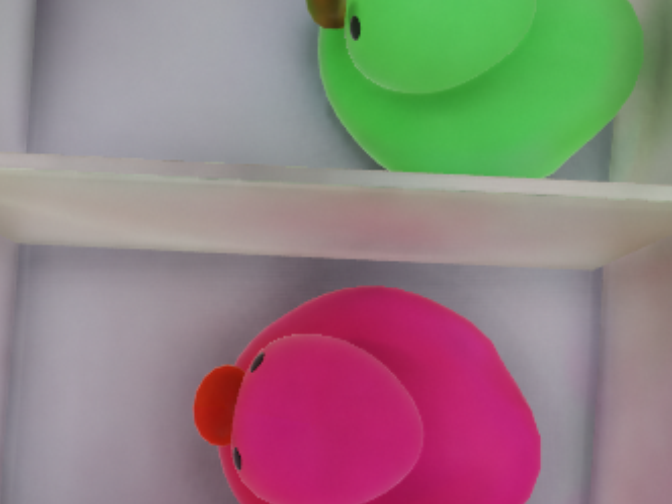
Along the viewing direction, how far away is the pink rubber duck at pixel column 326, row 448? 13.8cm
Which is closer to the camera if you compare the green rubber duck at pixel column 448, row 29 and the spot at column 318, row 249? The green rubber duck at pixel column 448, row 29
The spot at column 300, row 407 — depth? 13.9cm
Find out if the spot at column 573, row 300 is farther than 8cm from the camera Yes
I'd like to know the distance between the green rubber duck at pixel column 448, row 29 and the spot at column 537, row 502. 8.7cm
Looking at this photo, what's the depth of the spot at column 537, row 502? 18.7cm
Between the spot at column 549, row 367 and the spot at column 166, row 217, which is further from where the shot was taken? The spot at column 549, row 367
